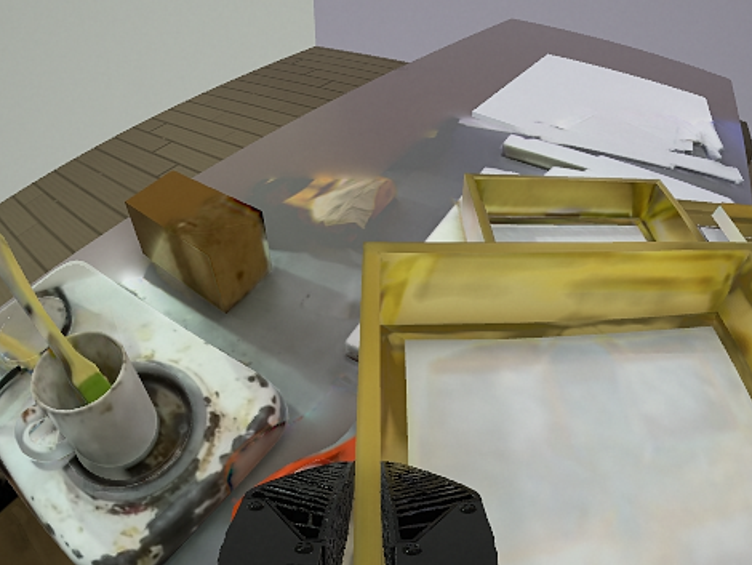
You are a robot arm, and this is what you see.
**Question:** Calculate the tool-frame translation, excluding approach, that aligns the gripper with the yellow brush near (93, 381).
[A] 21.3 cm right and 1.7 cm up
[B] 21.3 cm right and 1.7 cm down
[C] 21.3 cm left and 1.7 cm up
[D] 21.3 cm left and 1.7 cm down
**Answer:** [D] 21.3 cm left and 1.7 cm down

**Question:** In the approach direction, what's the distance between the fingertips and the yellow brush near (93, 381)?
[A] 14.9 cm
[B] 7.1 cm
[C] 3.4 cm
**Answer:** [A] 14.9 cm

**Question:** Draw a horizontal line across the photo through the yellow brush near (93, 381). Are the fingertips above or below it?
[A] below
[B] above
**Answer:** [A] below

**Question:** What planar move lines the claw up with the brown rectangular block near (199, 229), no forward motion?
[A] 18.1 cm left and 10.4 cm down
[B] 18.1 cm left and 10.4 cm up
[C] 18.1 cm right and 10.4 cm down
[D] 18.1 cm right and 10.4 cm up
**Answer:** [B] 18.1 cm left and 10.4 cm up

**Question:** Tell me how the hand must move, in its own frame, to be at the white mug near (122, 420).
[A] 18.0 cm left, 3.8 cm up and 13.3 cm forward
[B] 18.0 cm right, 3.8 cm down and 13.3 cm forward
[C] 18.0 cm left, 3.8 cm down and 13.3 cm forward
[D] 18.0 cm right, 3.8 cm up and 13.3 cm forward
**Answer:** [C] 18.0 cm left, 3.8 cm down and 13.3 cm forward

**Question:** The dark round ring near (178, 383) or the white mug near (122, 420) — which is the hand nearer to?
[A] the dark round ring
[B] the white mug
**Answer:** [B] the white mug

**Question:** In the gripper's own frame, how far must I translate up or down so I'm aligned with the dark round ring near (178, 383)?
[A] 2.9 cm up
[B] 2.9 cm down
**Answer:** [B] 2.9 cm down

